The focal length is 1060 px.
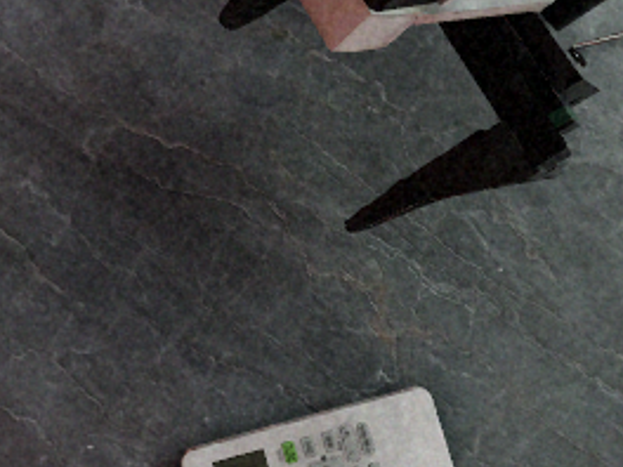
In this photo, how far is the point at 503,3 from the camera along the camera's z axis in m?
0.34

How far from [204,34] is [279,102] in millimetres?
54

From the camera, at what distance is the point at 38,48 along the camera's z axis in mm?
554

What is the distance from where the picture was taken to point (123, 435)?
21.58 inches

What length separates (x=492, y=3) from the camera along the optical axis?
13.18 inches

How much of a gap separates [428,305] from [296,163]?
98mm

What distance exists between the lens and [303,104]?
0.56 metres

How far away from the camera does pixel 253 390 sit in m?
0.55

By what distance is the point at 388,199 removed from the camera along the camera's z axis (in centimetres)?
39.5

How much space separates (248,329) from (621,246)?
0.19 metres

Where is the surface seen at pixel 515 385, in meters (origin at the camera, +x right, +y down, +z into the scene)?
(0.100, 0.075, 0.556)

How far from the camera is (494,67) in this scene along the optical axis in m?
0.36

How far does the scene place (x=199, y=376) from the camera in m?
0.55

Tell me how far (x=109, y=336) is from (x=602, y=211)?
0.26 metres

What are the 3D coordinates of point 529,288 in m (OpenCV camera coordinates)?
(0.108, 0.027, 0.559)

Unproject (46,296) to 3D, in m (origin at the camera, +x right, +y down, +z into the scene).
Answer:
(-0.140, 0.033, 0.549)
